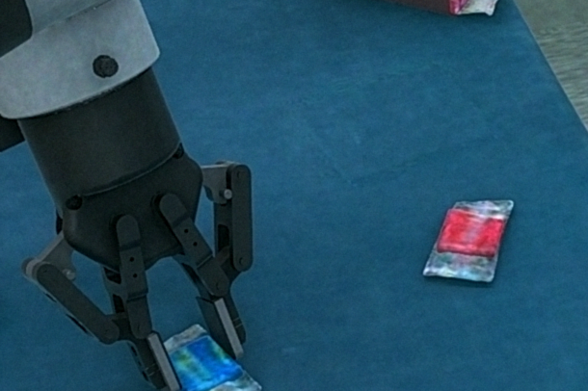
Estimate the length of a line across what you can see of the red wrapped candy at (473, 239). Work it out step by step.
Real size: about 3.7 cm
Edge pixels: (440, 230), (499, 246)
Size in pixels = sqrt((499 - 440)^2 + (246 - 230)^2) = 61 px
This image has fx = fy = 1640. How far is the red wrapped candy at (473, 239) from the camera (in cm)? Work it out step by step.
Depth = focal length * real size / size in pixels = 1640 * 3.7 / 61 = 99.5 cm
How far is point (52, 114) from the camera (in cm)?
81.8
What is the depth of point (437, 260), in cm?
97.1
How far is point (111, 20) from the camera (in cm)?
80.8
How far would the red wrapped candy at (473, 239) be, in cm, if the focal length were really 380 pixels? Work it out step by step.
Depth = focal length * real size / size in pixels = 380 * 3.7 / 61 = 23.0 cm
